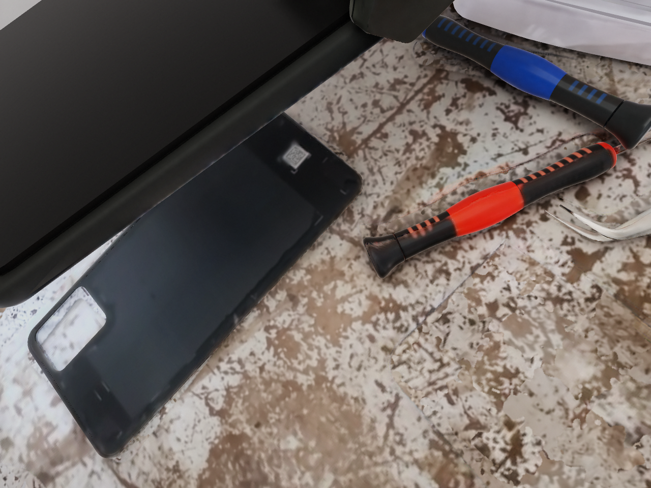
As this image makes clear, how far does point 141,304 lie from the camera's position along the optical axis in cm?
18.2

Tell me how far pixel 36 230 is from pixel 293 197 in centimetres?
11.3

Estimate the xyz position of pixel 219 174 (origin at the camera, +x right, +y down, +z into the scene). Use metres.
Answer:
(-0.047, -0.031, 0.187)

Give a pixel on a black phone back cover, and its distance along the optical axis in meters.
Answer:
(196, 288), 0.177 meters

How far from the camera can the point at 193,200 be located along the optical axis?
0.19m

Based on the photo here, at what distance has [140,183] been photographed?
0.07 m

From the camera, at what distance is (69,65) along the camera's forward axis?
0.292ft

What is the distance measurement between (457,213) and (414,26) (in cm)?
8.6

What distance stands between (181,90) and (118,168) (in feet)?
0.06

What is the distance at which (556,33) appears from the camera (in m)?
0.16

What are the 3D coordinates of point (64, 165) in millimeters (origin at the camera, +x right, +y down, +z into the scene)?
(-47, -14, 76)

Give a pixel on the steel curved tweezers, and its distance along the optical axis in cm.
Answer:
(629, 229), 13.9 cm

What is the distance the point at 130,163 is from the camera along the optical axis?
0.235 ft

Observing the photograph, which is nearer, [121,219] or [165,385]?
[121,219]

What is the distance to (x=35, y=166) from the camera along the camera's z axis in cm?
7.8

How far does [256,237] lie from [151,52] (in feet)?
0.33

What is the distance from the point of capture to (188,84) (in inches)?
3.00

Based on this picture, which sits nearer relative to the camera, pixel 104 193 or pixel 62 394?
pixel 104 193

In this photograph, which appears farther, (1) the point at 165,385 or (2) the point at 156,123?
(1) the point at 165,385
